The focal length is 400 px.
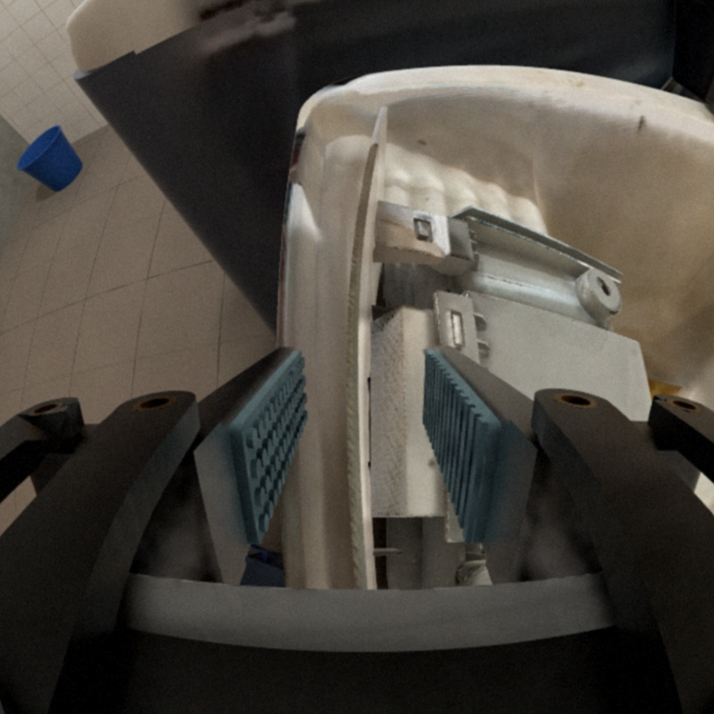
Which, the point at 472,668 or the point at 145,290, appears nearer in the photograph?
the point at 472,668

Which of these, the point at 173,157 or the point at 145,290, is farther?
the point at 145,290

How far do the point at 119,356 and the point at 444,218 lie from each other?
130.8 cm

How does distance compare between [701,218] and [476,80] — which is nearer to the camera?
[476,80]

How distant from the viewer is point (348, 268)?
0.715 ft

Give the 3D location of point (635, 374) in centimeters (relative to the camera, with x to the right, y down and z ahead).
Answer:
(14.8, 0.2, 18.1)

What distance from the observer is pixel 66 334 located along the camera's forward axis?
1271 millimetres

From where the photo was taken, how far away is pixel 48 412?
0.045 meters

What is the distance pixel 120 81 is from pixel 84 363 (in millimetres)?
1214

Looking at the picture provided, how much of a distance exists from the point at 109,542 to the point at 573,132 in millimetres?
355

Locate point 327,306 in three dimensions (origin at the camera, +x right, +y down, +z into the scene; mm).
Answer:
(-15, -26, 204)

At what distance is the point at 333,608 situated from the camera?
0.069 ft

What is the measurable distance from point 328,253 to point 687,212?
1.178 ft

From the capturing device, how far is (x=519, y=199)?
281 mm

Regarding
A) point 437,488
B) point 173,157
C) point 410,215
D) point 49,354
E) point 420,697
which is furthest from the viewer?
point 49,354

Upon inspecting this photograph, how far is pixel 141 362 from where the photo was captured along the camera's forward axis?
116.2 cm

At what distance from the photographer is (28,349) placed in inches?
50.85

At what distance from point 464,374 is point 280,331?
0.110m

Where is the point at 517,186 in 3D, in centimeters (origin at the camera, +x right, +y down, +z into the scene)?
(12.2, -13.7, 28.1)

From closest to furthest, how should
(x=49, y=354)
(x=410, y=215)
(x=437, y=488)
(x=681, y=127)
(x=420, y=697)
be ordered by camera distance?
(x=420, y=697)
(x=437, y=488)
(x=410, y=215)
(x=681, y=127)
(x=49, y=354)

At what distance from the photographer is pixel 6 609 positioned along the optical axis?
0.012 meters

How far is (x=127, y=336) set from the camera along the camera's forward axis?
1210mm

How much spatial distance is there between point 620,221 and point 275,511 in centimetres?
93.4
